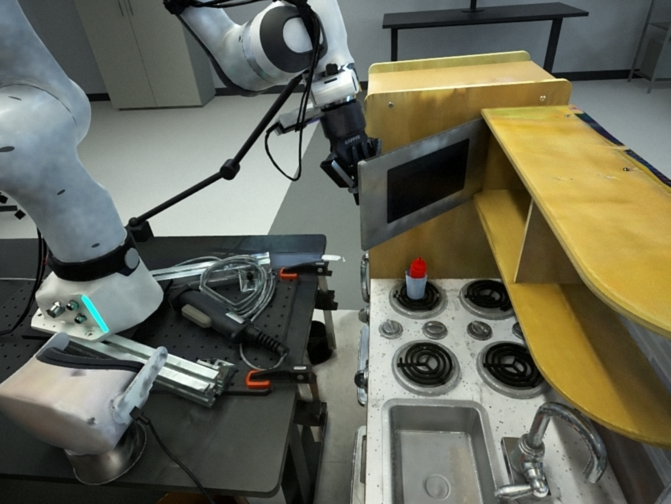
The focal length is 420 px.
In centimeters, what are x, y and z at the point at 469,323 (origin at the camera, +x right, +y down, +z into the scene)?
(29.3, 15.7, 92.2)

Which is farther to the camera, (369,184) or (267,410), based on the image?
(369,184)

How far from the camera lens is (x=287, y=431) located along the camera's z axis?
0.598 meters

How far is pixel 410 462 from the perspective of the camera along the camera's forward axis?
2.478 ft

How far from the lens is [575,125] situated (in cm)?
71.1

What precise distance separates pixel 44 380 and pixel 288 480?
27.57 inches

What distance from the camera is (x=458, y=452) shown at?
2.505ft

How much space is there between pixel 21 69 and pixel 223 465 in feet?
1.914

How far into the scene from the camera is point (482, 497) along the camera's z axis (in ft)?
2.286

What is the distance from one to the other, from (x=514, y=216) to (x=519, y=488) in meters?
0.468

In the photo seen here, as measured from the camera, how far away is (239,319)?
73.1 centimetres

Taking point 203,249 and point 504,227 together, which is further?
point 203,249

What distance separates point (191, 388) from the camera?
613 mm

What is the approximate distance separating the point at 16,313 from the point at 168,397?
42.4 centimetres

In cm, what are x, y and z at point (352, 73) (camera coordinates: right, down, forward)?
(2.6, -27.6, 65.3)

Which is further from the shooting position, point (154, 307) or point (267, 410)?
point (154, 307)

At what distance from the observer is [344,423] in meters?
1.370
